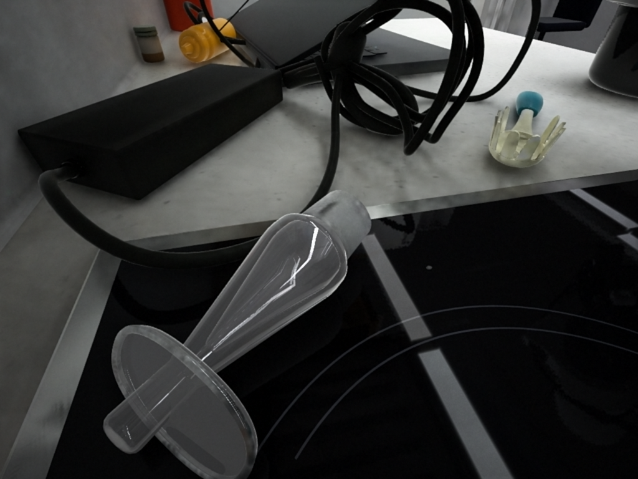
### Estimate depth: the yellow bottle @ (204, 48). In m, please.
Maybe 0.364 metres.

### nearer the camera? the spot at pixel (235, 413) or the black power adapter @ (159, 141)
That's the spot at pixel (235, 413).

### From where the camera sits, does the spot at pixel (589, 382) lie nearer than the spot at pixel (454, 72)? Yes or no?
yes

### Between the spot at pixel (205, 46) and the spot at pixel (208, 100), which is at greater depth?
The spot at pixel (205, 46) is the farther one.

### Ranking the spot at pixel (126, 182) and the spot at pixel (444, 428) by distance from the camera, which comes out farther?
It's the spot at pixel (126, 182).

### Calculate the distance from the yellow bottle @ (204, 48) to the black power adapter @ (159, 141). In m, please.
My estimate is 0.274 metres.

